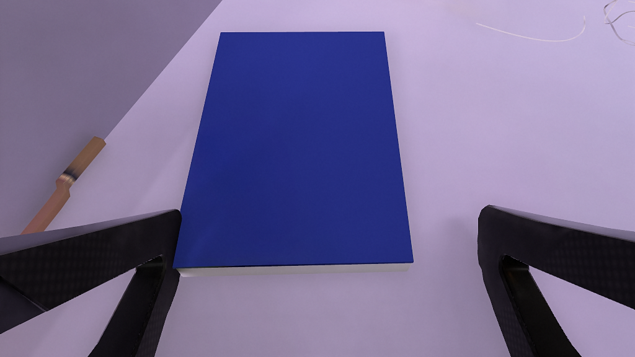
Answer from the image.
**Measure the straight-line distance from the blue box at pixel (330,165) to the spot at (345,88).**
1.3in

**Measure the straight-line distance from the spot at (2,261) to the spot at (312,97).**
3.8in

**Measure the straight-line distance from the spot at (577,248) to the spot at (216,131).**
3.8in

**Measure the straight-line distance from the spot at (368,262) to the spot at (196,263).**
1.7in

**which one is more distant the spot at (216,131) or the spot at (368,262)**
The spot at (216,131)

